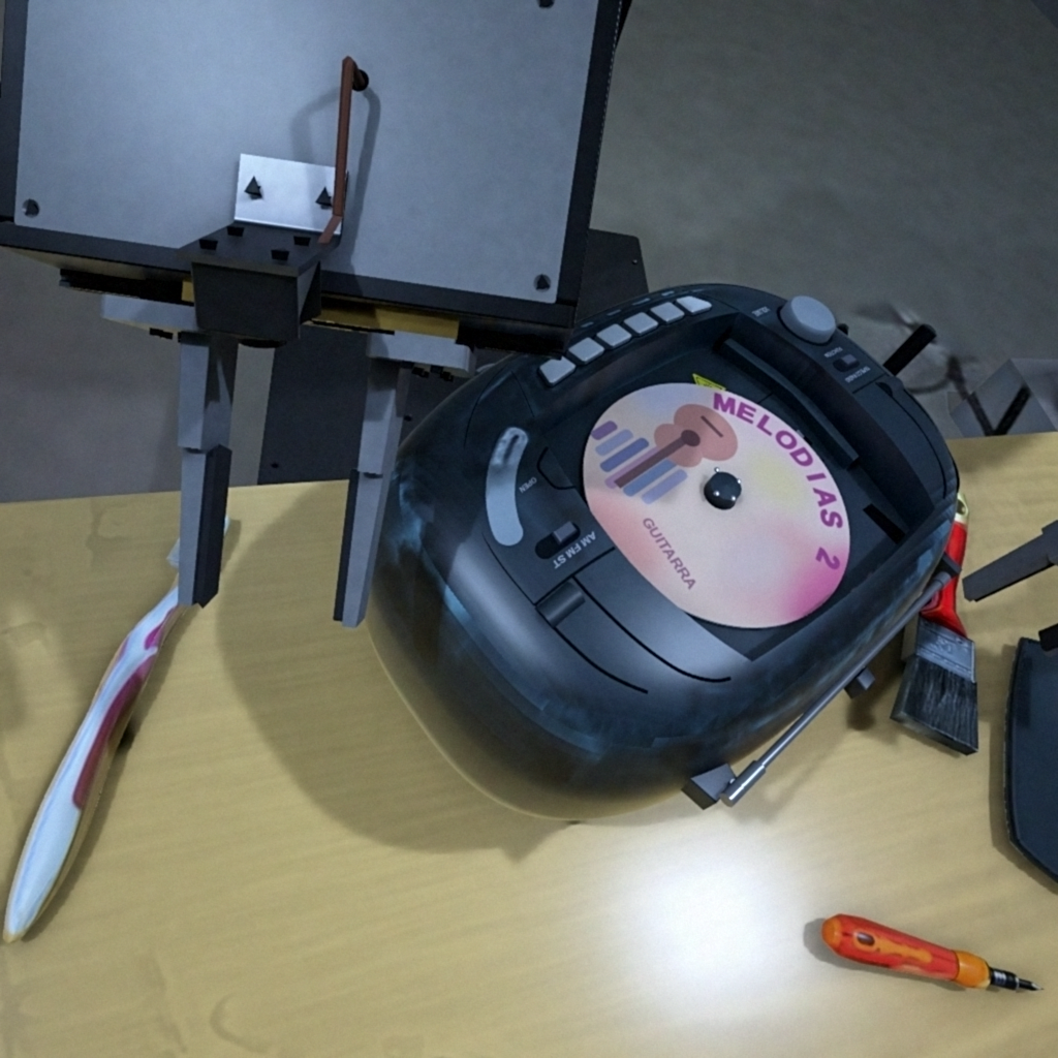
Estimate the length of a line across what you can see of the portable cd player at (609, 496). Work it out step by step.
Actual span ≈ 18.6 cm
Opposite edges: (494, 363), (807, 724)
Span in the image = √((807 − 494)² + (724 − 363)²) = 478 px
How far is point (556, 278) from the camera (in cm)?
20.6
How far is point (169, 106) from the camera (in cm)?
20.1
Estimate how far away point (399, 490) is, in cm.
29.3
